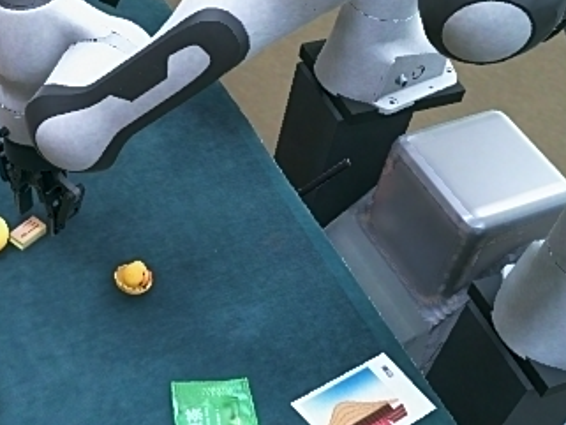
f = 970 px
Q1. What's the distance between the green square packet at [198, 402] and the picture card at [355, 418], in metres?
A1. Around 0.19 m.

Q2. Has the green square packet at [198, 402] got more than 1.9 m of space between it and the camera? (Y/N)
A2. N.

Q3. Judge whether the picture card at [355, 418] lies more than 2 m away from the camera. (Y/N)
A3. N.

